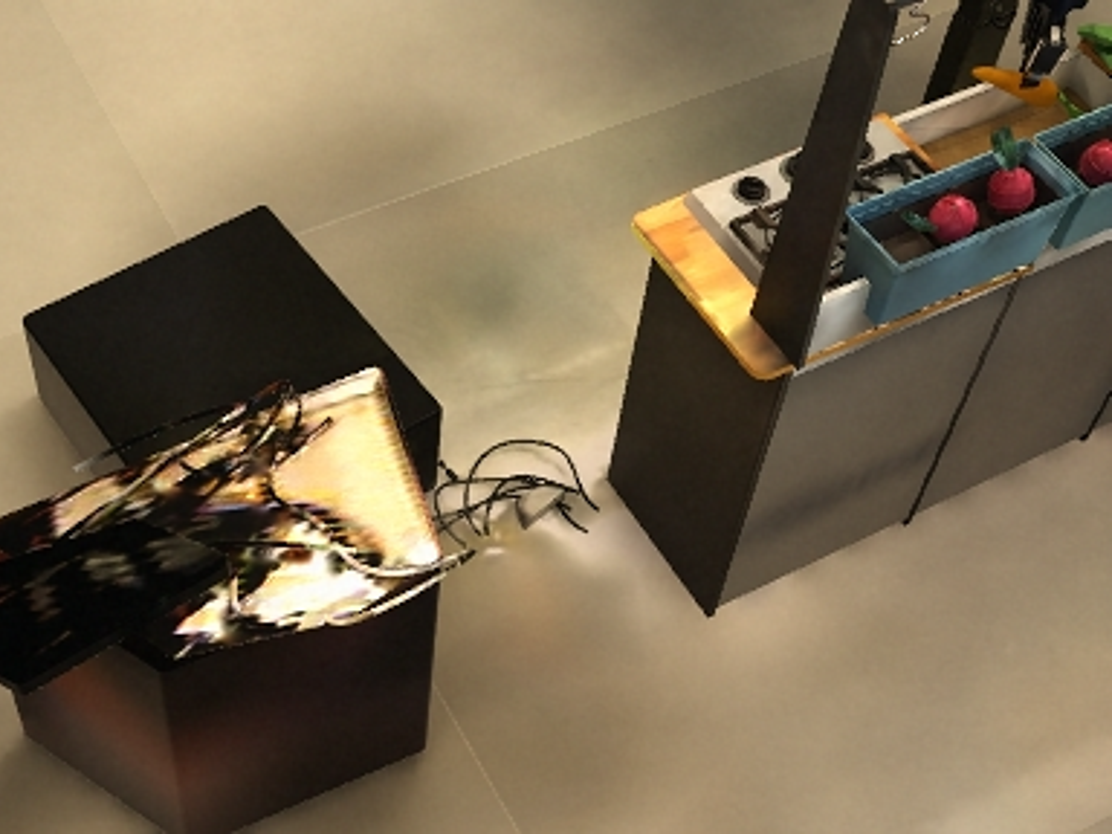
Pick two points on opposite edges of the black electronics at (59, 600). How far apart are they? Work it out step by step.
Actual size ~ 14.0 cm
Opposite edges: (43, 547), (80, 664)
Apparent size = sqrt((80 - 43)**2 + (664 - 547)**2) = 123 px
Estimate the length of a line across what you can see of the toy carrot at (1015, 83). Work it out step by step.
Actual size ~ 12.8 cm
Opposite edges: (973, 70), (1071, 102)
Apparent size = sqrt((1071 - 973)**2 + (102 - 70)**2) = 103 px
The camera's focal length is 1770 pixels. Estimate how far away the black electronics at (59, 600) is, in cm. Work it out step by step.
Depth = focal length * actual size / apparent size = 1770 * 14.0 / 123 = 201.5 cm
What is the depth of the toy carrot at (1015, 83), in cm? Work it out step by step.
Depth = focal length * actual size / apparent size = 1770 * 12.8 / 103 = 220.0 cm
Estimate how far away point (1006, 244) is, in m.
2.01
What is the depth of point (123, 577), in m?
1.92
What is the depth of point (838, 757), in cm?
237.3
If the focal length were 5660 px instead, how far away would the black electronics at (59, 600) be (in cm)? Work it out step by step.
Depth = focal length * actual size / apparent size = 5660 * 14.0 / 123 = 644.2 cm
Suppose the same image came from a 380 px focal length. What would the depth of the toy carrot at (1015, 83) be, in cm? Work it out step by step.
Depth = focal length * actual size / apparent size = 380 * 12.8 / 103 = 47.2 cm
